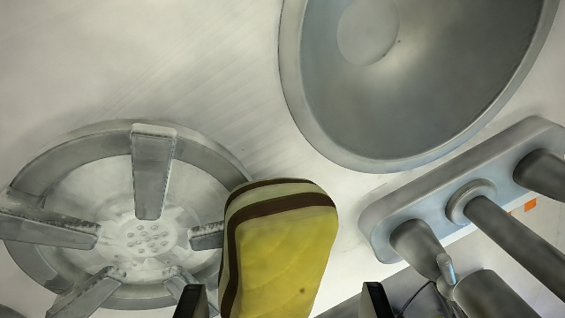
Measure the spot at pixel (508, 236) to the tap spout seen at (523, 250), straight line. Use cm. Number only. 1.0
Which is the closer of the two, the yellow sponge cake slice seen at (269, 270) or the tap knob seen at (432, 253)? yellow sponge cake slice
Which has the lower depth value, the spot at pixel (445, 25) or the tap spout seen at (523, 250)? tap spout seen at (523, 250)
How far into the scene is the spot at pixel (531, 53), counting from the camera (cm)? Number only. 17.1
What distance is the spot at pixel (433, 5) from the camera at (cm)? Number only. 19.8
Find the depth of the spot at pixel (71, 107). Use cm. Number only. 12.8
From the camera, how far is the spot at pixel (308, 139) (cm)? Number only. 16.4
